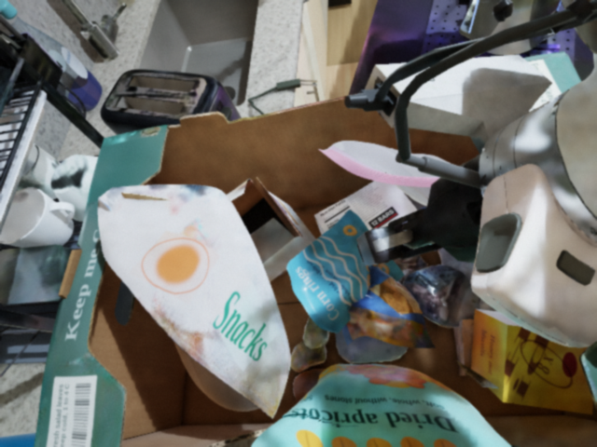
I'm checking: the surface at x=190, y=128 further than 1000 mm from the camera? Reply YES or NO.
NO
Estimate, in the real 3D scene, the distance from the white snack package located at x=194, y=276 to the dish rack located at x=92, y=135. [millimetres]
499 mm
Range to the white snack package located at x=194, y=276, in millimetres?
358 mm
